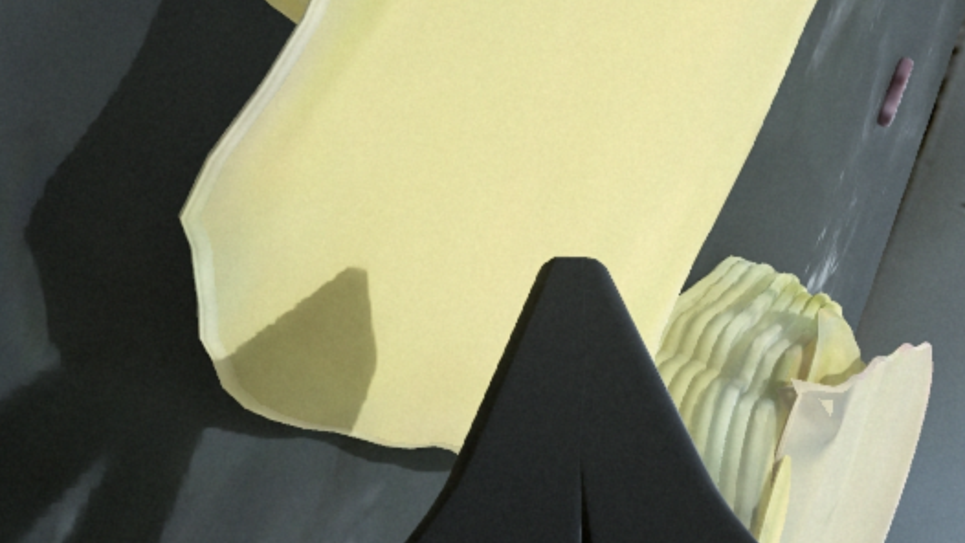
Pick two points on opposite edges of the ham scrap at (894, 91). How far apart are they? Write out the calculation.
Physical size ≈ 2.1 cm
Opposite edges: (882, 126), (907, 58)
Apparent size = sqrt((907 - 882)^2 + (126 - 58)^2) = 72 px
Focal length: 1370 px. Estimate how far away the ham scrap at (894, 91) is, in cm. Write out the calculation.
Depth = focal length * physical size / apparent size = 1370 * 2.1 / 72 = 40.0 cm
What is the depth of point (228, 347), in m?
0.11
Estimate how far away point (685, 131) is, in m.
0.19
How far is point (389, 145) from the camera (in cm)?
11.9
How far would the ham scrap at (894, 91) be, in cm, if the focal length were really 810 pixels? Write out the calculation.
Depth = focal length * physical size / apparent size = 810 * 2.1 / 72 = 23.6 cm
